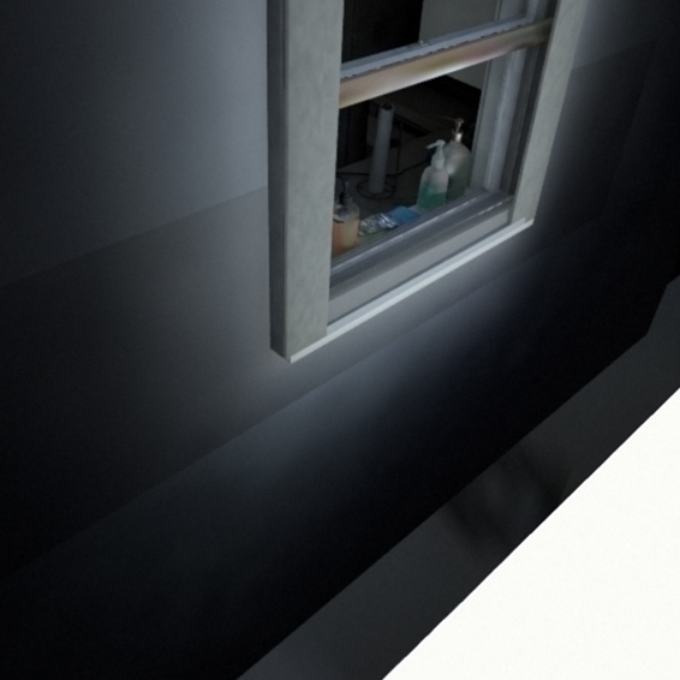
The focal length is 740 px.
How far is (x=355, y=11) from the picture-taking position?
9.096 ft

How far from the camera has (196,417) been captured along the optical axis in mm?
1360

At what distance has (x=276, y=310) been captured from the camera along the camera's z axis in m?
1.326

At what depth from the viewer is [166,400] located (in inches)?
50.36

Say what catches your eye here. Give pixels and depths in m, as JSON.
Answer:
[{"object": "soap bottle", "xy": [431, 186], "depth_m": 1.761}, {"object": "window sash", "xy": [500, 145], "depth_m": 1.708}, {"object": "paper towel roll", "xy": [375, 183], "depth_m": 2.344}]

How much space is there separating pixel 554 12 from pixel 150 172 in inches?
37.68

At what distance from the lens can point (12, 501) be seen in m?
1.156

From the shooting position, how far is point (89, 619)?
4.776ft

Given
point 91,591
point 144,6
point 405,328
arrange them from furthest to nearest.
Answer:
point 405,328 → point 91,591 → point 144,6

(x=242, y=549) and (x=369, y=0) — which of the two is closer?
(x=242, y=549)

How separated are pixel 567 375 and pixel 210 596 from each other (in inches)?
65.00

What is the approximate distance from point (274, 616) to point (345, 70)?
1.474 meters

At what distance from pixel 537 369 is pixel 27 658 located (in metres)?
1.764

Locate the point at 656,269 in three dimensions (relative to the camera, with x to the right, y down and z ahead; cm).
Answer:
(127.6, -28.3, 292.6)

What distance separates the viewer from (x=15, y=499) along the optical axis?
1157mm

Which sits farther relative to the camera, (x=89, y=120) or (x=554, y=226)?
(x=554, y=226)

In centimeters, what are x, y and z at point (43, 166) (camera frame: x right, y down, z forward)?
(-35.6, -20.9, 90.3)

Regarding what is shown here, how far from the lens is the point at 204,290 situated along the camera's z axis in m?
1.203
